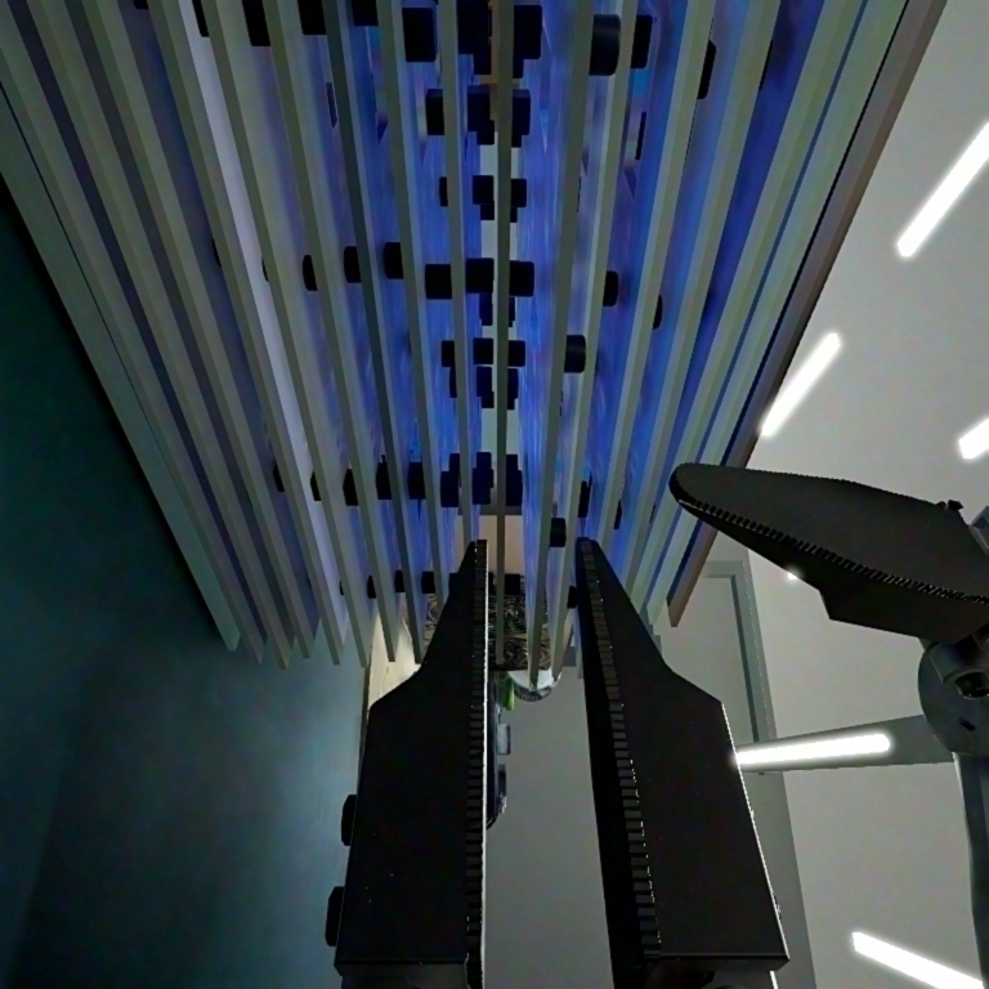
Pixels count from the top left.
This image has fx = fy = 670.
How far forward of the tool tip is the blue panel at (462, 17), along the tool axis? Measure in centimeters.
The blue panel at (462, 17) is 2.7 centimeters ahead.
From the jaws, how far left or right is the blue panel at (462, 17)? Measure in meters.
Maybe 0.010 meters to the left.
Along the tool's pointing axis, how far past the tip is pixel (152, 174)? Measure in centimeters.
1.7 centimeters more.
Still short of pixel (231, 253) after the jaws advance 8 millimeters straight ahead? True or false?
True
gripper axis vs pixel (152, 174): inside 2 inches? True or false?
False
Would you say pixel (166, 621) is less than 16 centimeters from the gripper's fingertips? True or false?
True
